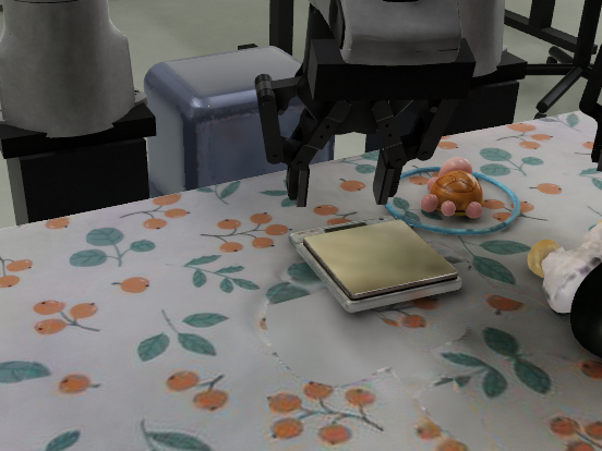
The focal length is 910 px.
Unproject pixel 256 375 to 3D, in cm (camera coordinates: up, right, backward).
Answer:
(-10.8, -3.2, -64.8)

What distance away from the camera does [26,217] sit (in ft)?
3.290

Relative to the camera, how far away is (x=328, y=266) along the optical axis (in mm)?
751

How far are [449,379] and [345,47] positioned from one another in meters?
0.270

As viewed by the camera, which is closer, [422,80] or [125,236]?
[422,80]

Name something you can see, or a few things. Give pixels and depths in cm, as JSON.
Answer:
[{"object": "blue ring", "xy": [500, 184], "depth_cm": 92.2}, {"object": "silver scale", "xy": [404, 270], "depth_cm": 74.9}, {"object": "orange turtle toy", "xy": [456, 194], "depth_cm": 86.2}]

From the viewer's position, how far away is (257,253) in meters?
0.799

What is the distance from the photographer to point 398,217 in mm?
858

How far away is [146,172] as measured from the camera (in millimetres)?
1028

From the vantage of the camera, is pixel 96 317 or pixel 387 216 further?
pixel 387 216

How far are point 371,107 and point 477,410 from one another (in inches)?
8.60

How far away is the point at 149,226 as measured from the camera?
83.6cm

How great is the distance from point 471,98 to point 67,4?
52.5 cm

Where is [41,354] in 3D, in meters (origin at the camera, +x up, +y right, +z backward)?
(-0.096, -0.192, -0.660)

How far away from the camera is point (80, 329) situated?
0.689 metres

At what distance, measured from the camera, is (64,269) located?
76.5cm

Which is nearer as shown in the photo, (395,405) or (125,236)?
(395,405)

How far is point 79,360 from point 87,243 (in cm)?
17.3
